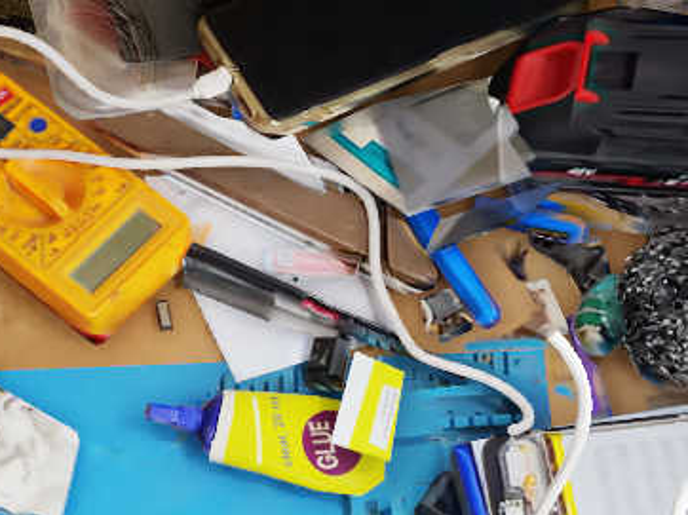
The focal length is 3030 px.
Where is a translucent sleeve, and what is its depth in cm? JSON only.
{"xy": [458, 143], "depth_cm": 135.3}
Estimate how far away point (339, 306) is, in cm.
135.3
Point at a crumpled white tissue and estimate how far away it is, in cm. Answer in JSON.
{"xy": [14, 453], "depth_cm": 132.1}
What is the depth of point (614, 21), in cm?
135.3
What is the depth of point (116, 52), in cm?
140.5
